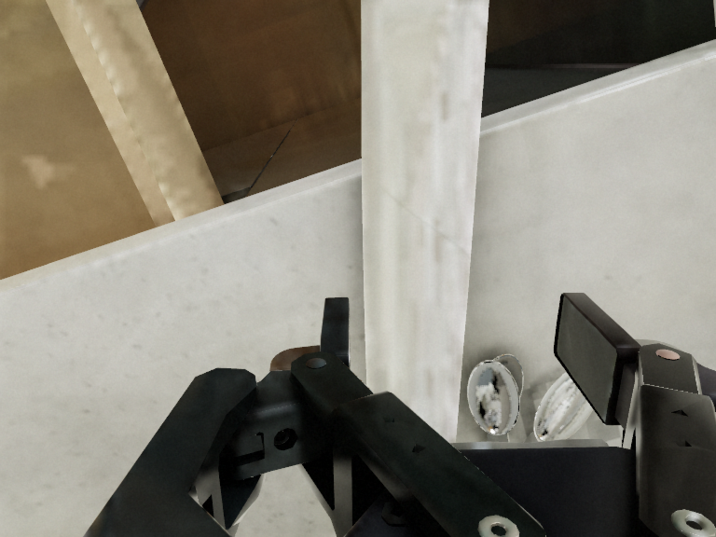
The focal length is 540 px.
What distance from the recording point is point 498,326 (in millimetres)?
268

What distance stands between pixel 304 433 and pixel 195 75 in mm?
1089

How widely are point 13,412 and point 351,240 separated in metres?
0.193

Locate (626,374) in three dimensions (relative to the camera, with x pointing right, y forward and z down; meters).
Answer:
(0.063, 0.127, 0.025)

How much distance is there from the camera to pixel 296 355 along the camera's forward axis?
0.133 meters

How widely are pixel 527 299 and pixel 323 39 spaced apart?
3.060ft

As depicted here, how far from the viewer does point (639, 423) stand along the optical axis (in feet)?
0.308

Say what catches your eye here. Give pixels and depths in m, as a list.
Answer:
- steel measuring spoons (498, 392): 0.276 m

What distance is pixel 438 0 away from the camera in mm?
184

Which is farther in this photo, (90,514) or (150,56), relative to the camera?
(150,56)

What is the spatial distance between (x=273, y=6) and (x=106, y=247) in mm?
907

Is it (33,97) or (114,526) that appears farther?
(33,97)

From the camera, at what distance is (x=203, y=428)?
9.8cm

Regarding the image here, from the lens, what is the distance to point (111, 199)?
16.10 inches

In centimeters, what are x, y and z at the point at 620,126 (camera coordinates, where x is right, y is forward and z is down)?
(11.4, 23.6, -6.2)

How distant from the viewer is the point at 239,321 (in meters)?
0.262

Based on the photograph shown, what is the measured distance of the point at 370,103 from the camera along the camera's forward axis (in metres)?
0.203

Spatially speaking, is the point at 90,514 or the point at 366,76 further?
the point at 90,514
